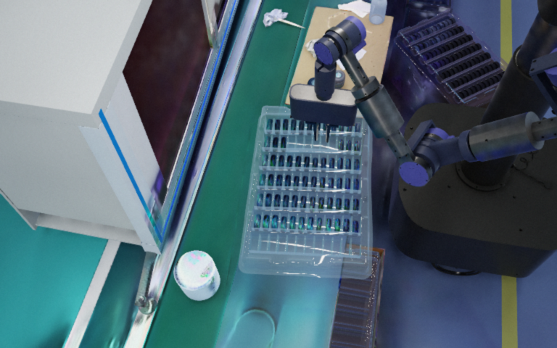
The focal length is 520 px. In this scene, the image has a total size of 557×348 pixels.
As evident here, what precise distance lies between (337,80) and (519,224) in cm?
85.2

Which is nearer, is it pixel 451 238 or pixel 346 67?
pixel 346 67

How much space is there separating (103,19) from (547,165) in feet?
5.427

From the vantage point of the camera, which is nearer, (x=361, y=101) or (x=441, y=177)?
(x=361, y=101)

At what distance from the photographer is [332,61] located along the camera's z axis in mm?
1069

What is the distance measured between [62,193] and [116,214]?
125mm

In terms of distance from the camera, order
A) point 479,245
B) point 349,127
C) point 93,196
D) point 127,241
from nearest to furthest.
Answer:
point 93,196 < point 127,241 < point 349,127 < point 479,245

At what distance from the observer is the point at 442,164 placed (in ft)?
3.934

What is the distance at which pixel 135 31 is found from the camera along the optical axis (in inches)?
39.60

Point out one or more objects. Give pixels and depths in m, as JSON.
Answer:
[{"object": "clear white squeeze bottle", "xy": [379, 16], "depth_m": 1.678}, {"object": "crumpled grey cloth", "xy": [275, 12], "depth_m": 1.763}, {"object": "white roll", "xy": [200, 270], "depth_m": 1.230}]

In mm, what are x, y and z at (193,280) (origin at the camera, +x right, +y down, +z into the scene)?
(-199, 250, 1218)

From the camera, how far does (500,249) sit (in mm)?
1828

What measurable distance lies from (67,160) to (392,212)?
4.430ft

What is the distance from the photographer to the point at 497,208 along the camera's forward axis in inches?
73.05

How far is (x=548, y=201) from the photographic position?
185.9cm

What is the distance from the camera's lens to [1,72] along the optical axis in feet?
3.057

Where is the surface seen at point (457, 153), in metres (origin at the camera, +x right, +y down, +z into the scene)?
(0.397, -0.046, 1.156)

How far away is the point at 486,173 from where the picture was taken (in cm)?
181.9
